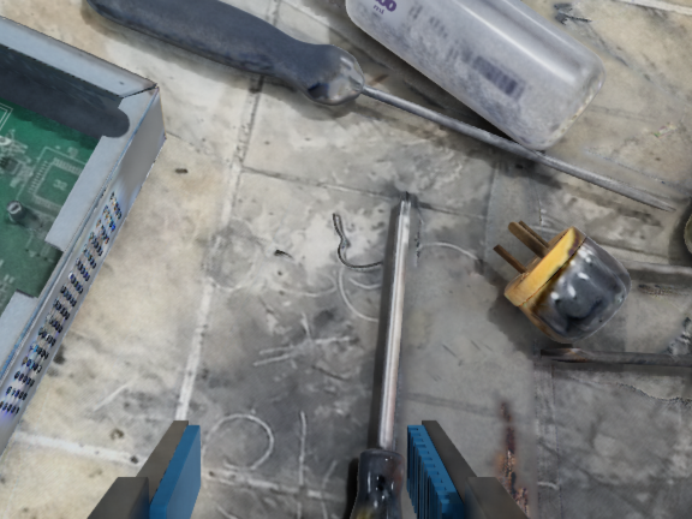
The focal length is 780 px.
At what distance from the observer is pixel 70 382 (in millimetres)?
272

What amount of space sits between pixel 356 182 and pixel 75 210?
11.4cm

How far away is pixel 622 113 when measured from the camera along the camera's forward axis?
0.34 metres

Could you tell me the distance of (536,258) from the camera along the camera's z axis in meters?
0.29

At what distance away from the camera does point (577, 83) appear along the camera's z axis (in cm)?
28.7

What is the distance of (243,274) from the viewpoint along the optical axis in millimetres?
293

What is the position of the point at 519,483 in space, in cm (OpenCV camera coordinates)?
(6.2, 8.1, 28.5)

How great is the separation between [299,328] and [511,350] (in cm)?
8.1

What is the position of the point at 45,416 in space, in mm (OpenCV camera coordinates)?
(-105, 55, 268)

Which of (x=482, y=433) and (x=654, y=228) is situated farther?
(x=654, y=228)

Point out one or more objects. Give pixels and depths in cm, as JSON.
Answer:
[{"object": "clear spray bottle", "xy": [440, 42], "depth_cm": 29.5}, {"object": "yellow grey power plug", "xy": [584, 297], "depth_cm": 27.2}, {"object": "grey handled screwdriver", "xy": [240, 36], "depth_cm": 29.7}]

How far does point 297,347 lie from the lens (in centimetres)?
28.8

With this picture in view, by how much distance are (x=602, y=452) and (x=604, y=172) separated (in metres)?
0.11

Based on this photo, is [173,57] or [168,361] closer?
[168,361]

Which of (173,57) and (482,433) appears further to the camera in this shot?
(173,57)

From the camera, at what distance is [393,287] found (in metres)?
0.29

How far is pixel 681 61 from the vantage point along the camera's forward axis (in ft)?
1.14
